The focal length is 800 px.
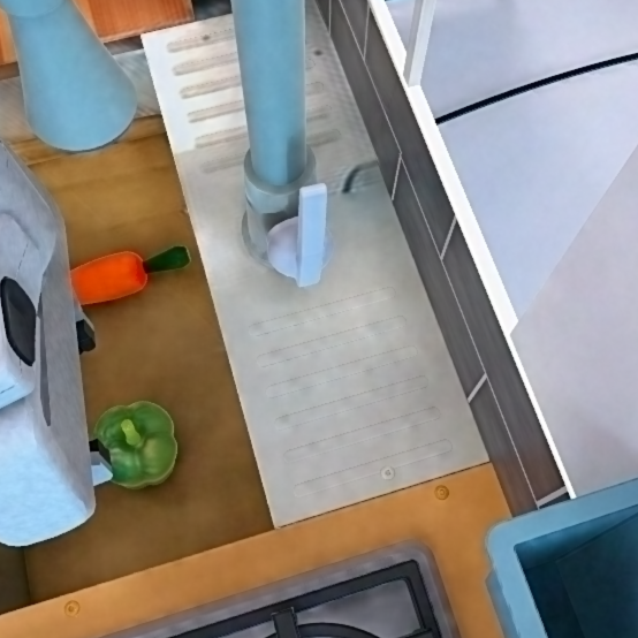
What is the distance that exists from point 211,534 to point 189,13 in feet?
1.085

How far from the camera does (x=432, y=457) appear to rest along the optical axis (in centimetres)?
41.5

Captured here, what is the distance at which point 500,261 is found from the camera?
103.9 cm

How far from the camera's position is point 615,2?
3.921 feet

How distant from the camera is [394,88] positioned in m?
0.401

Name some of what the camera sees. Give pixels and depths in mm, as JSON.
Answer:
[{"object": "orange carrot", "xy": [108, 283], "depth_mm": 531}, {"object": "green bell pepper", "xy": [147, 458], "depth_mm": 459}, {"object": "tap lever", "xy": [293, 238], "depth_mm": 388}]

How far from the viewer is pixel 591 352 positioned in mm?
261

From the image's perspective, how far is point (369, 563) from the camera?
1.261ft

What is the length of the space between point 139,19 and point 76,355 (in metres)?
0.247

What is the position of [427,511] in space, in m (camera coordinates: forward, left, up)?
(0.405, -0.055, -0.098)

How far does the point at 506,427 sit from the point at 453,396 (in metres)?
0.056

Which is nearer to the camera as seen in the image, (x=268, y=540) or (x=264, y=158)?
(x=264, y=158)

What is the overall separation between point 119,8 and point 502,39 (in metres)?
0.793

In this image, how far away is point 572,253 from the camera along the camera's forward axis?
254mm

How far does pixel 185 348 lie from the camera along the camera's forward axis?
0.543 meters

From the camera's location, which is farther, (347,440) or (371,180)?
(371,180)

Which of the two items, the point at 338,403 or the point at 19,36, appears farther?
the point at 338,403

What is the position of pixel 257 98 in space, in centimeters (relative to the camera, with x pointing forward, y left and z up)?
(32.6, 2.5, 9.0)
